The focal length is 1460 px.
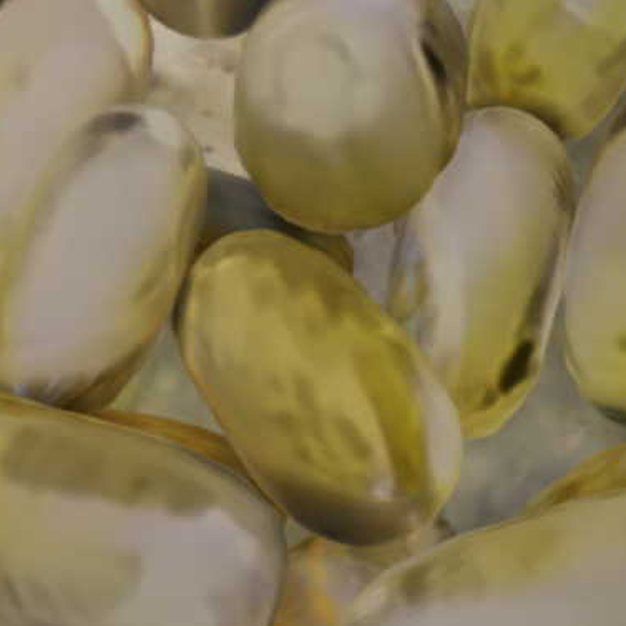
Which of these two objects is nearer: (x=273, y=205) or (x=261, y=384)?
(x=261, y=384)

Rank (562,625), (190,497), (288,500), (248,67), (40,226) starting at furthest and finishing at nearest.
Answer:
(248,67) > (40,226) > (288,500) > (190,497) > (562,625)

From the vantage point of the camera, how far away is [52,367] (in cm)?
44.4

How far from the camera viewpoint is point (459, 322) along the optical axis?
1.597ft

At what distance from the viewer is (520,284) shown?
0.496 m

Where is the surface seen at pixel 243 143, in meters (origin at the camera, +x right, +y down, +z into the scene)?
(-0.024, -0.058, 0.501)

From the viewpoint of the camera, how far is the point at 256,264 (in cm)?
46.9

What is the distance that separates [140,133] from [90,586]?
0.172 meters

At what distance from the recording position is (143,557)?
1.249 feet

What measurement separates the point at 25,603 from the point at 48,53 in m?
0.229

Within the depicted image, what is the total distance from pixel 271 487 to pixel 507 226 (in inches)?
5.14

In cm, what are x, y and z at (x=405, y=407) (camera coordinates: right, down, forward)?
(2.7, 2.7, 42.1)

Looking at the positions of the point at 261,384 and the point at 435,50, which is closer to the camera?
the point at 261,384

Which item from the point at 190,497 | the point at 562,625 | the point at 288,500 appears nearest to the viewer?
the point at 562,625

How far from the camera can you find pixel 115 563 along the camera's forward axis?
37.9 centimetres

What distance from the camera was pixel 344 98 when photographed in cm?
47.7

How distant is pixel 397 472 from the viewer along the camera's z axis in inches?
16.51

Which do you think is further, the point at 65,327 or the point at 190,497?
the point at 65,327

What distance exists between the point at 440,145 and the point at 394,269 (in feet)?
0.156

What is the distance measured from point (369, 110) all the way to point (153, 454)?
0.470 feet

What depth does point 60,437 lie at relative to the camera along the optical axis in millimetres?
403

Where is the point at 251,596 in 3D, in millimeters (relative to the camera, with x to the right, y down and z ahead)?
(-16, 76, 389)

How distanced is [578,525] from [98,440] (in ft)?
0.437
